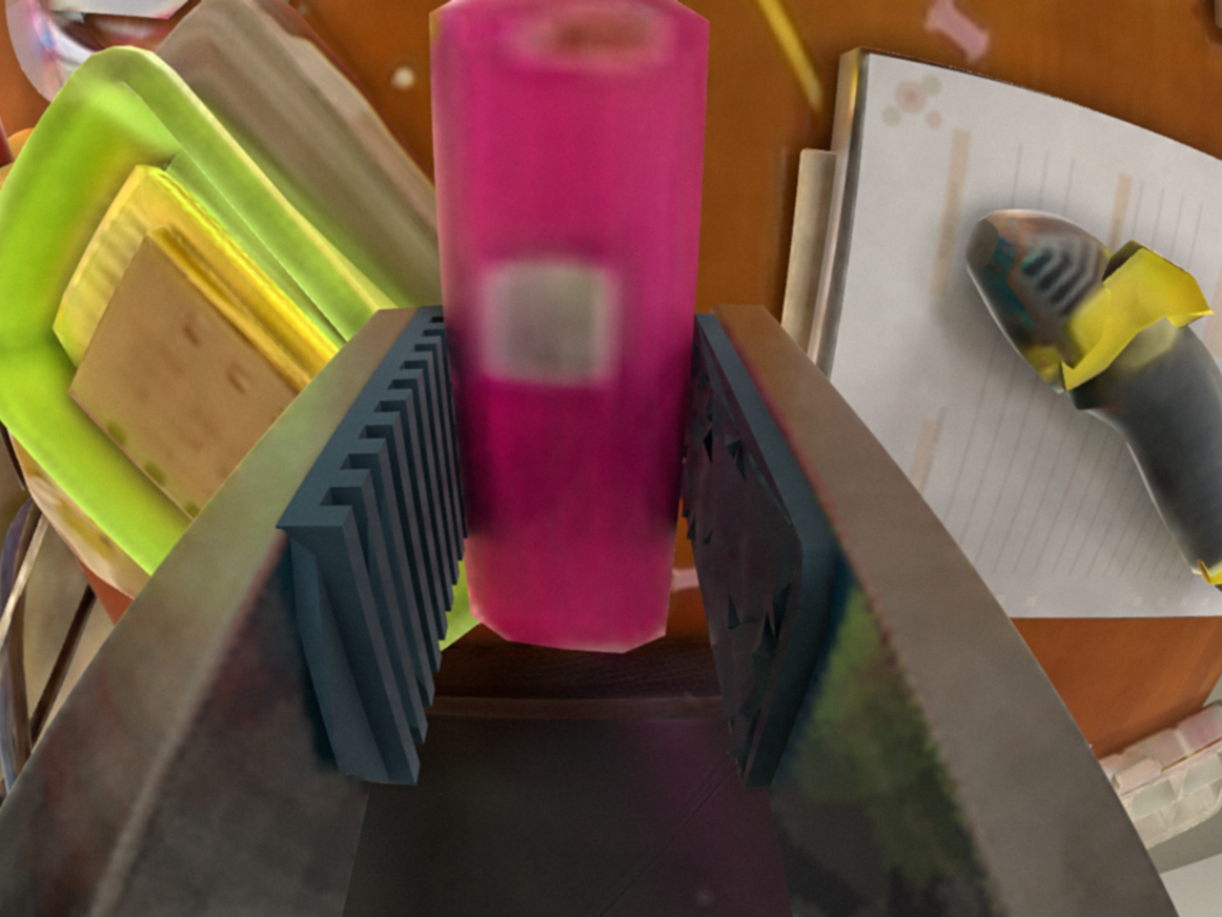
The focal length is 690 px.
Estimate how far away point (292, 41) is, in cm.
9.9
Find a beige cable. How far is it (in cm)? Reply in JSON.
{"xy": [12, 600], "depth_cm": 21.1}
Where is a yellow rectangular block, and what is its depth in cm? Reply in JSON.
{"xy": [311, 352], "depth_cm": 11.6}
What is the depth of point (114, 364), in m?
0.12
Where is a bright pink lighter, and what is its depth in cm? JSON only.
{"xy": [541, 226], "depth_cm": 5.4}
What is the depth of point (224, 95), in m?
0.10
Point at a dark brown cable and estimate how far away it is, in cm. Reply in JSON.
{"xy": [65, 654], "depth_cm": 25.1}
